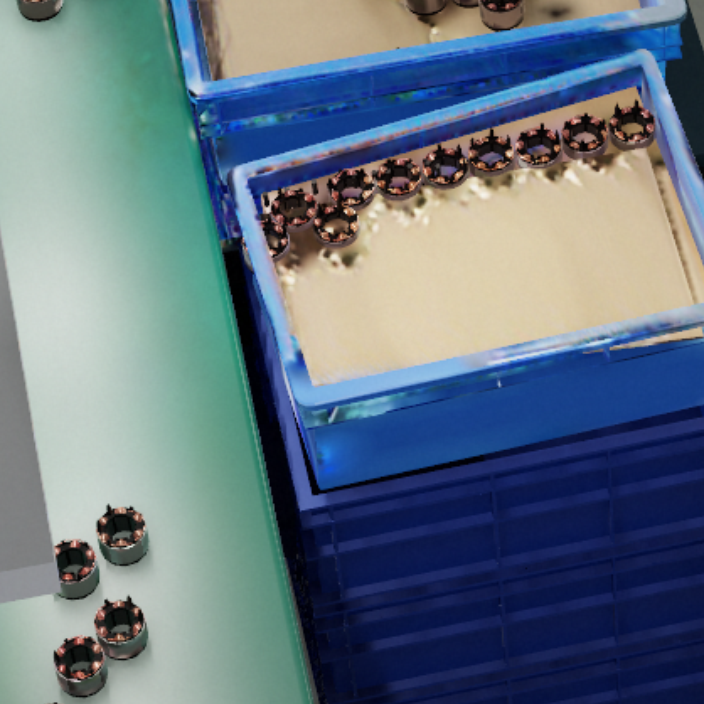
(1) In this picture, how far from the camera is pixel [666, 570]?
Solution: ~4.76 meters.
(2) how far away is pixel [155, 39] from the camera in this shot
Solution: ~4.69 meters.
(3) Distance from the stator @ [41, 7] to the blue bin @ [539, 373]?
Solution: ~0.70 meters.
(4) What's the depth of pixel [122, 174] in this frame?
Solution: ~4.58 meters.
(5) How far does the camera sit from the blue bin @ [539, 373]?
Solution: ~4.43 meters.
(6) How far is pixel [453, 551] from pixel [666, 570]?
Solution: ~0.25 meters.
